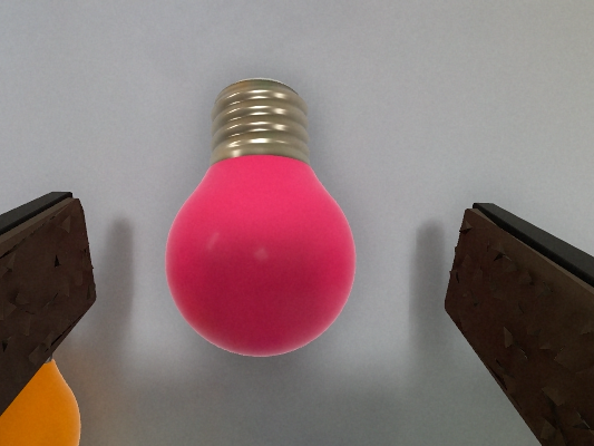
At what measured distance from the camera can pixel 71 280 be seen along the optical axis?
0.239 feet

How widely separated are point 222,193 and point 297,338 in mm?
32

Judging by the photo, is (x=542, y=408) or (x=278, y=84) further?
(x=278, y=84)

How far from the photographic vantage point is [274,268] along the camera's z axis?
6.7 cm

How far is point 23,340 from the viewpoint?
0.059 m

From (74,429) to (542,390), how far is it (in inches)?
4.23

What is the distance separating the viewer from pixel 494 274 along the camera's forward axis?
0.226 ft

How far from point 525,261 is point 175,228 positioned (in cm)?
6.3

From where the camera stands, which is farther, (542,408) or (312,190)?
(312,190)

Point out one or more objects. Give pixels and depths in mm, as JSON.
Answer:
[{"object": "pink light bulb", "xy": [297, 245], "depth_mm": 68}]

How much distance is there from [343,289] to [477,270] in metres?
0.025

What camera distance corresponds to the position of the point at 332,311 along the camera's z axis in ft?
0.250

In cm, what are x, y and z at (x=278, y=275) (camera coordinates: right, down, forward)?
(-0.4, 0.9, 6.7)

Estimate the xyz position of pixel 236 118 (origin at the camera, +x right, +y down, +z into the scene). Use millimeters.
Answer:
(-14, -23, 84)

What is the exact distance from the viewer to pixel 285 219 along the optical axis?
0.069 metres

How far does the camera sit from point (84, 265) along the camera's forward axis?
0.077 m

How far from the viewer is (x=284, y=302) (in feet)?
0.224

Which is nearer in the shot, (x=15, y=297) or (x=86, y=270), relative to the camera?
(x=15, y=297)
